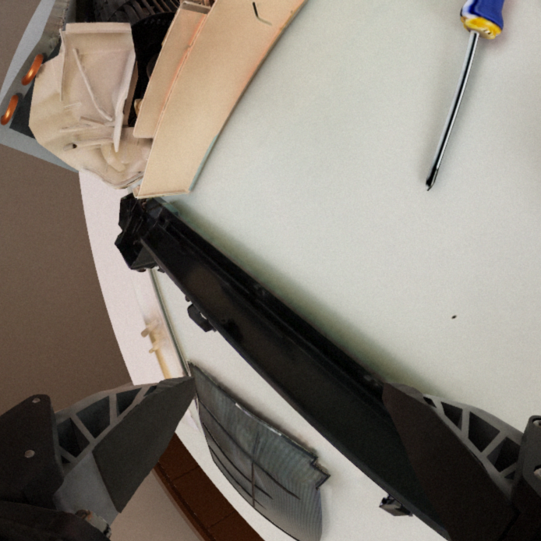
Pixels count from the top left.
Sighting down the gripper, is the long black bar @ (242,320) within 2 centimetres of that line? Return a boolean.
False
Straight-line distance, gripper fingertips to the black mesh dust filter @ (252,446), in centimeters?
28.7 centimetres.
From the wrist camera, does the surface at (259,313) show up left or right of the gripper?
Left.
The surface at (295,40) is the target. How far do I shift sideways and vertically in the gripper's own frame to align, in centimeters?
0.2 centimetres right / 23.0 centimetres up.
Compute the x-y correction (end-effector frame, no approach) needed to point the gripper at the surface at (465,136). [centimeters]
9.2 centimetres right / 12.5 centimetres up.
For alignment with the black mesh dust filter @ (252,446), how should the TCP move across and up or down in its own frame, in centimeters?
5.4 centimetres left / 18.6 centimetres down.
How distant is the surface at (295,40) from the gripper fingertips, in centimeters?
24.8 centimetres.
